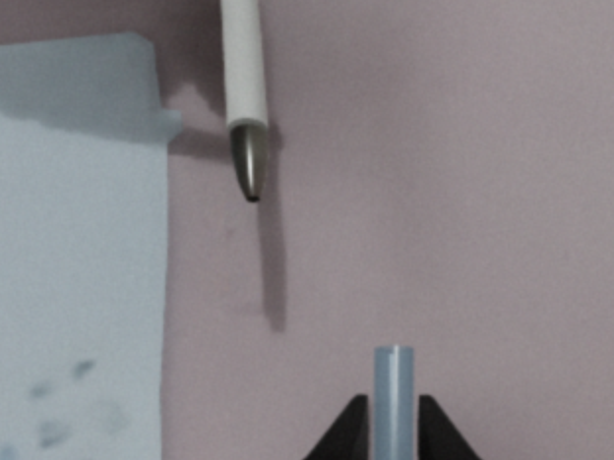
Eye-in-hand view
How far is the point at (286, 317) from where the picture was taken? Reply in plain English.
Somewhere near 16.7 centimetres.
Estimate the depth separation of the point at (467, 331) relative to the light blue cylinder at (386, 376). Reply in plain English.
Something like 5.3 centimetres.
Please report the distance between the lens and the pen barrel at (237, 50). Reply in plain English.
I'd say 11.5 centimetres.
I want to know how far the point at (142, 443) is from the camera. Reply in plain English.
15.3 centimetres or so.
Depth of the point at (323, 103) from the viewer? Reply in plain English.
Maybe 20.4 centimetres.
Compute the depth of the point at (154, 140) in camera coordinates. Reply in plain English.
Roughly 20.3 centimetres.
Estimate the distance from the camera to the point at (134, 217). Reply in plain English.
Roughly 18.8 centimetres from the viewpoint.
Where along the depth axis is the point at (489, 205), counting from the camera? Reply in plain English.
Approximately 17.4 centimetres.
